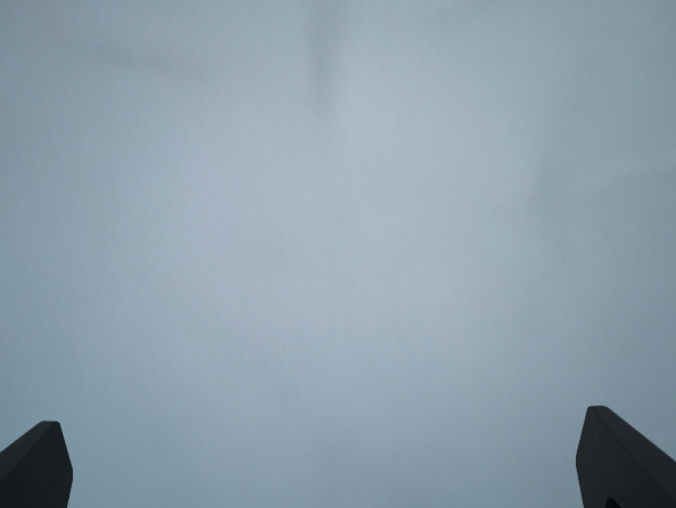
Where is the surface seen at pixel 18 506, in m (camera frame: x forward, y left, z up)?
(0.113, 0.047, -0.037)

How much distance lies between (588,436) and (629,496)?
0.71 inches

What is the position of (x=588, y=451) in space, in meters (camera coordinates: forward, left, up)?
(0.127, -0.042, -0.033)

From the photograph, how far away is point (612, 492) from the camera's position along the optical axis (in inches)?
4.55

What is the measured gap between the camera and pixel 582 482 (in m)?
0.130

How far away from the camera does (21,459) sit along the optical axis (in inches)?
4.49

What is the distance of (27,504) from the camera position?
0.116 metres

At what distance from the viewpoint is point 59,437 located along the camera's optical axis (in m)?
0.129

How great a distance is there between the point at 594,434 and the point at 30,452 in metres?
0.090

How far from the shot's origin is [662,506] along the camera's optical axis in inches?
3.91

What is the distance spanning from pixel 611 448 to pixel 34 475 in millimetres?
89

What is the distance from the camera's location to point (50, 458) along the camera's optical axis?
0.411ft

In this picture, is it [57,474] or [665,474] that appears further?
[57,474]

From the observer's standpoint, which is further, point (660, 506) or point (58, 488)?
point (58, 488)

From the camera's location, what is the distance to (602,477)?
120mm

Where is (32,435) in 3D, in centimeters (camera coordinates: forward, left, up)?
(12.2, 4.9, -2.9)

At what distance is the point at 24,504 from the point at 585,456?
90mm

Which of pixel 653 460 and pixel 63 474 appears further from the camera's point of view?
pixel 63 474

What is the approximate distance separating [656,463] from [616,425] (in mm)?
12

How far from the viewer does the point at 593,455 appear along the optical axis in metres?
0.125

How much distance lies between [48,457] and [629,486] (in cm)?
9.1
